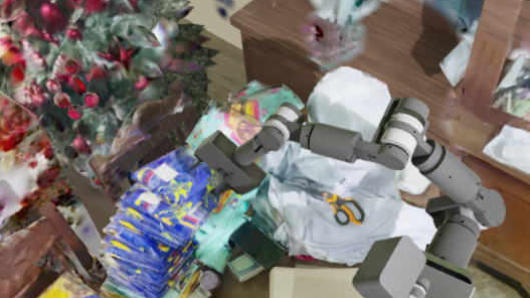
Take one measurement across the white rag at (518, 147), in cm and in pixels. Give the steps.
Actual size ≈ 13.4 cm
Edge pixels: (509, 166), (527, 130)
Apparent size = sqrt((527 - 509)^2 + (166 - 130)^2) = 40 px
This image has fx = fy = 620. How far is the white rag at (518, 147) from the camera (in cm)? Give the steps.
Depth = focal length * actual size / apparent size = 620 * 13.4 / 40 = 207.7 cm
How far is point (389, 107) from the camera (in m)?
1.272
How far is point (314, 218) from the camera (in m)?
1.734
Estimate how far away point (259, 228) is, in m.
1.811
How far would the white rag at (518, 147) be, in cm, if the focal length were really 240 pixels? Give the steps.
Depth = focal length * actual size / apparent size = 240 * 13.4 / 40 = 80.4 cm
